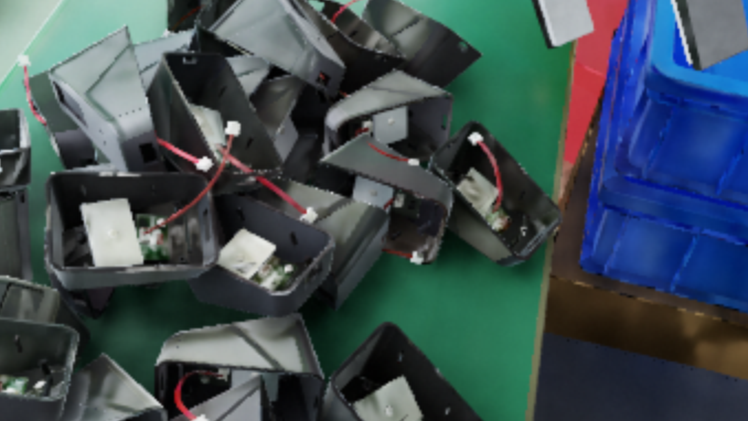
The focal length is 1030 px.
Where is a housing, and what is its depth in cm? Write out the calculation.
Pixel: (431, 47)
Edges: (361, 15), (464, 70)
Apparent size = sqrt((464 - 361)**2 + (70 - 15)**2) = 117 px
Physical size ~ 6.5 cm
Distance from the camera = focal length * physical size / apparent size = 1030 * 6.5 / 117 = 57.2 cm
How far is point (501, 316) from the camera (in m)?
0.470
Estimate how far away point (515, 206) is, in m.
0.510
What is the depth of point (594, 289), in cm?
96.3
